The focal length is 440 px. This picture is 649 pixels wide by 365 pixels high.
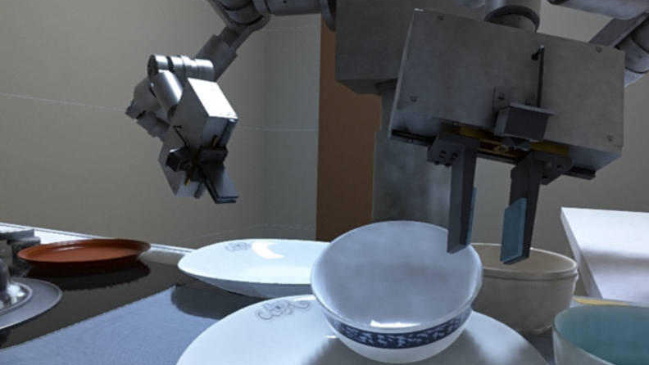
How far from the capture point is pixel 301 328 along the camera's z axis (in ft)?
1.09

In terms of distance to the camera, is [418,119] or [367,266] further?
[367,266]

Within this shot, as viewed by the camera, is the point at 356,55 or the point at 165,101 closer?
the point at 165,101

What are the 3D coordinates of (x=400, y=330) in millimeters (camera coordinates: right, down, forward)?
(45, 87, 253)

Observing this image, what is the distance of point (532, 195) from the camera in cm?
27.8

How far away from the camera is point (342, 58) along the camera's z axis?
0.81 metres

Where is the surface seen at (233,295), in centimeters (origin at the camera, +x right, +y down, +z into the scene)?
(-9.6, 12.0, 47.1)

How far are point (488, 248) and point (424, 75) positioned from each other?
24.1cm

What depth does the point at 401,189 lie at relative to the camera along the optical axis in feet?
2.59

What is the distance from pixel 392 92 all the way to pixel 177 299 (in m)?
0.54

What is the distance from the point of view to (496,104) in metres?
0.29

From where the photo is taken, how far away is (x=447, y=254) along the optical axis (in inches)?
13.24

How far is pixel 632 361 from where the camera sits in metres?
0.26

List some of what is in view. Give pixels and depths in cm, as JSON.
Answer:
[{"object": "white bowl", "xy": [369, 303], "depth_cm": 34.8}, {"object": "reddish-brown plate", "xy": [52, 256], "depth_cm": 58.9}]

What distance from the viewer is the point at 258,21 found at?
38.91 inches

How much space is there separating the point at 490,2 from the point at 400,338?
0.839 ft

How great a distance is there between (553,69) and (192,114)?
0.46 m

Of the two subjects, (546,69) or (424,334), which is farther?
(546,69)
